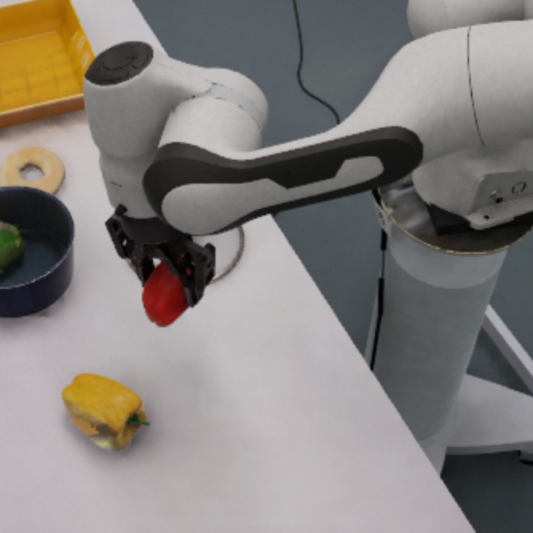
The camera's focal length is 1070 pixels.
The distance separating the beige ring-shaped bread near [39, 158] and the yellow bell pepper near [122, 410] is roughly 0.48 m.
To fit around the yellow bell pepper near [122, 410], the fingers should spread 0.10 m.
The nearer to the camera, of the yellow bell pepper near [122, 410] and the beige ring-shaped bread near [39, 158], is the yellow bell pepper.
